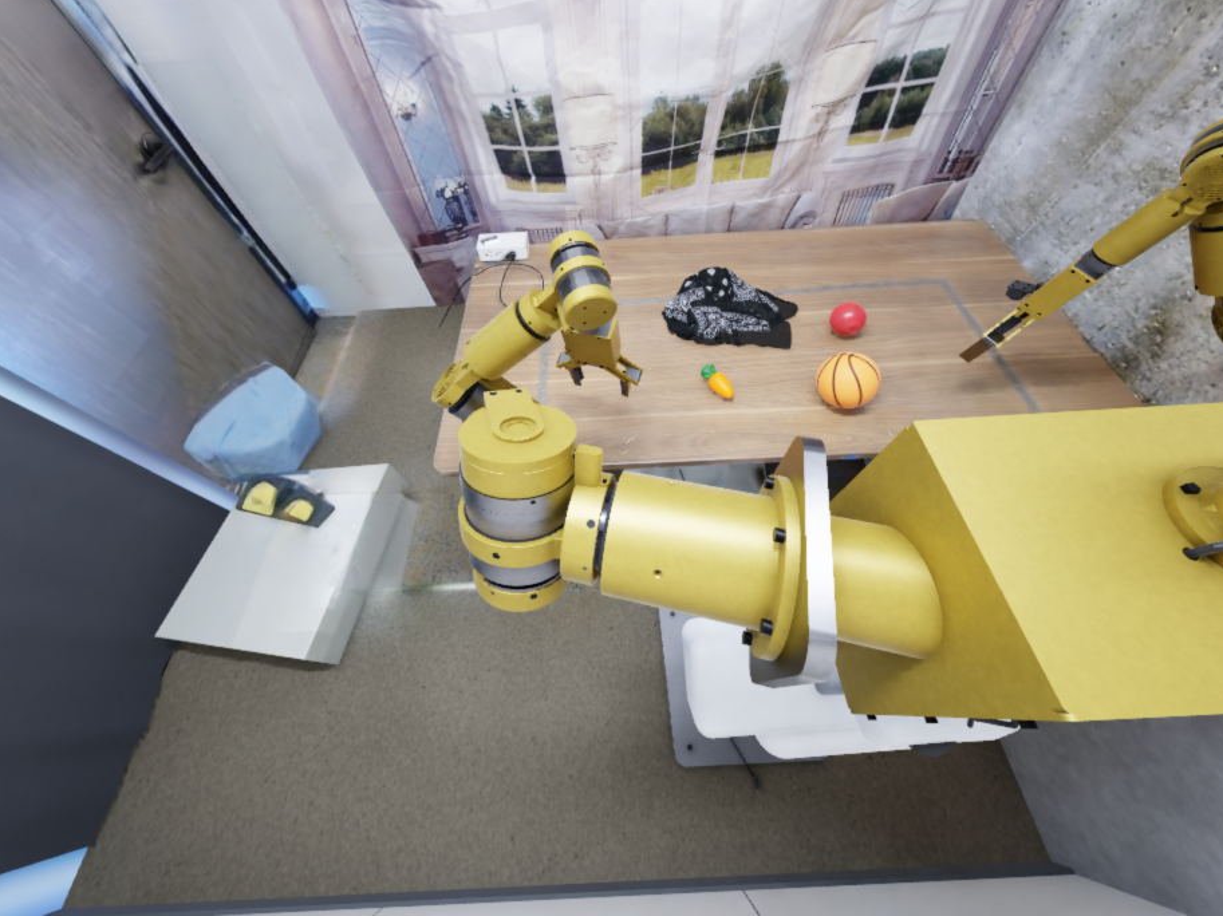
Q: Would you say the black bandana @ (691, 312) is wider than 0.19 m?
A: Yep
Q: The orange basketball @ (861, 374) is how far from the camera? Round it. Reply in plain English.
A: The distance between the lens and the orange basketball @ (861, 374) is 0.9 m.
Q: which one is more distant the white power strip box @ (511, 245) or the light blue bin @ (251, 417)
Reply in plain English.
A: Comparing the white power strip box @ (511, 245) with the light blue bin @ (251, 417), the object at greater depth is the light blue bin.
